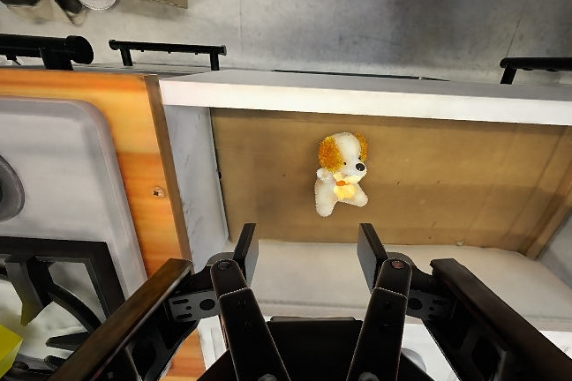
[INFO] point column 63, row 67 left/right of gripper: left
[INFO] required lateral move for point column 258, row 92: left
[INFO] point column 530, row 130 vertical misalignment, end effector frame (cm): 4.8 up
